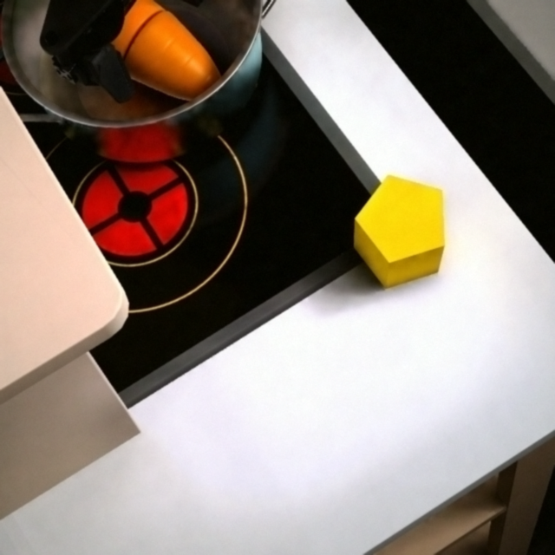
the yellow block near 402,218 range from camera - 56cm
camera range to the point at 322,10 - 65cm
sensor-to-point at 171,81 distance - 61cm
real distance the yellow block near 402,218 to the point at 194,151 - 12cm
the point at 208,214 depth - 61cm
